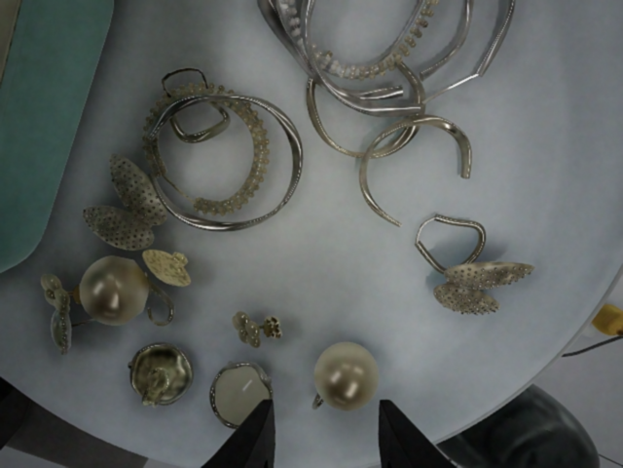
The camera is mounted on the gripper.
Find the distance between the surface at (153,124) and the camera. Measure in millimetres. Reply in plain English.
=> The camera sees the surface at (153,124) at a depth of 102 mm.
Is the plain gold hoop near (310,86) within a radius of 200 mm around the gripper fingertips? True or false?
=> True
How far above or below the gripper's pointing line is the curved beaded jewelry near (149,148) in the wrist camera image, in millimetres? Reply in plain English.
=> In the gripper frame, the vertical correction needed to align with the curved beaded jewelry near (149,148) is 71 mm up.
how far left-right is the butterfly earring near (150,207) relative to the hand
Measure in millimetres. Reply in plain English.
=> Laterally, the butterfly earring near (150,207) lies away from the gripper tips by 49 mm to the left.
